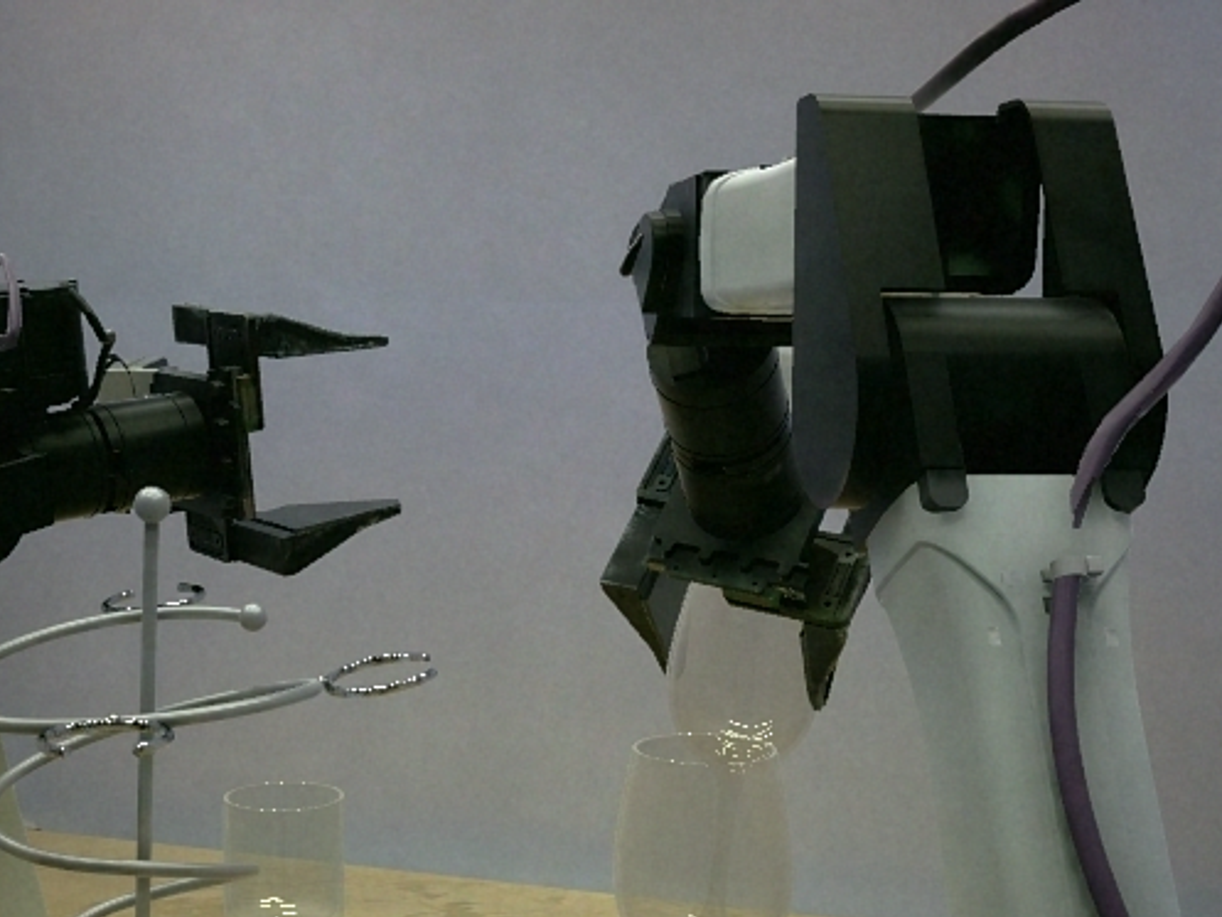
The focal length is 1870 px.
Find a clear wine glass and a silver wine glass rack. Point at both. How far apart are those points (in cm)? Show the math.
Clear wine glass: at (674, 849), depth ~ 76.9 cm
Silver wine glass rack: at (153, 721), depth ~ 65.7 cm
Difference in the image plane ~ 20.5 cm
Depth difference = 76.9 - 65.7 = 11.2 cm
Straight-line distance = sqrt(difference in the image plane**2 + depth difference**2) = sqrt(20.5**2 + 11.2**2) = 23.4 cm
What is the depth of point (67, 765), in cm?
144.6
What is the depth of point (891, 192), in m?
0.537
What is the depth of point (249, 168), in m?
1.364
